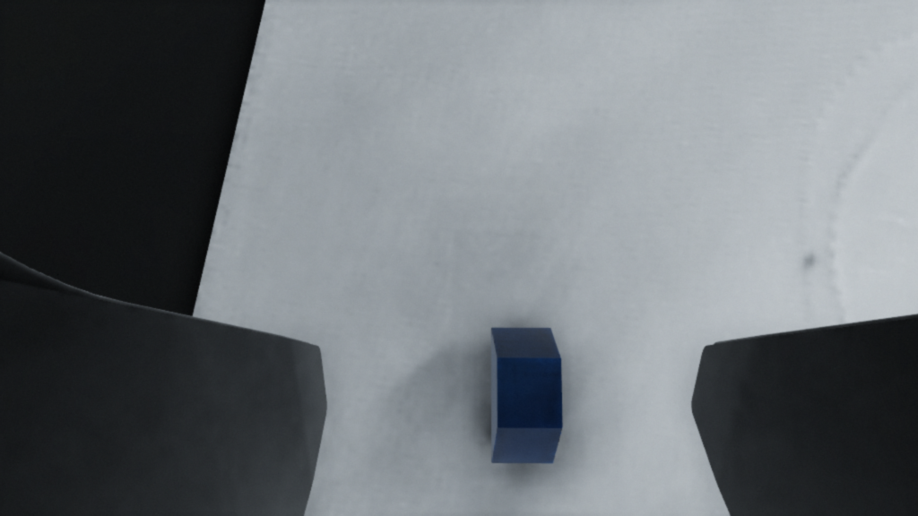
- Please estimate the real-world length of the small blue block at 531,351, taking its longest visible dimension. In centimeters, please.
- About 2.1 centimeters.
